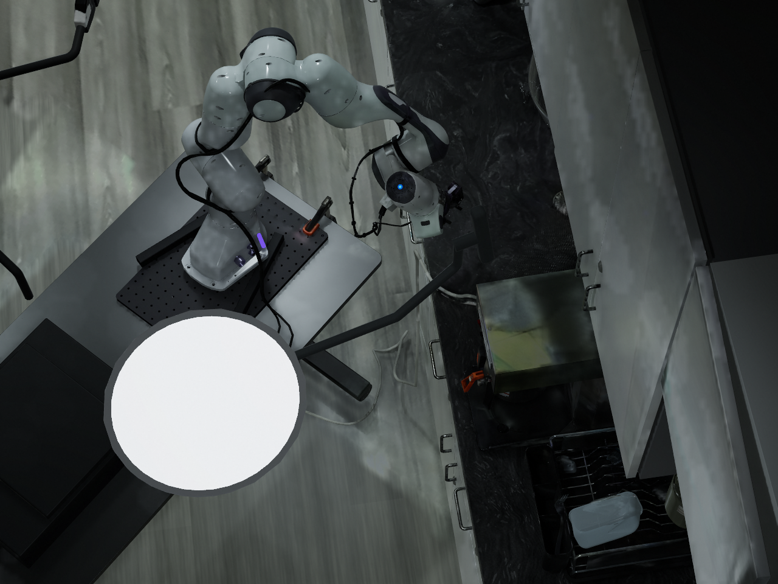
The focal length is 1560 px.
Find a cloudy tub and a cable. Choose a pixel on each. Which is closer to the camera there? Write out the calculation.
Cloudy tub: pixel (616, 511), depth: about 337.7 cm
Cable: pixel (403, 335), depth: about 465.7 cm
Comparison: 337.7 < 465.7
Closer: cloudy tub
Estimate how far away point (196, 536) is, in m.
4.437
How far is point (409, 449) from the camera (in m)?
4.547
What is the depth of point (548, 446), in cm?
349.8
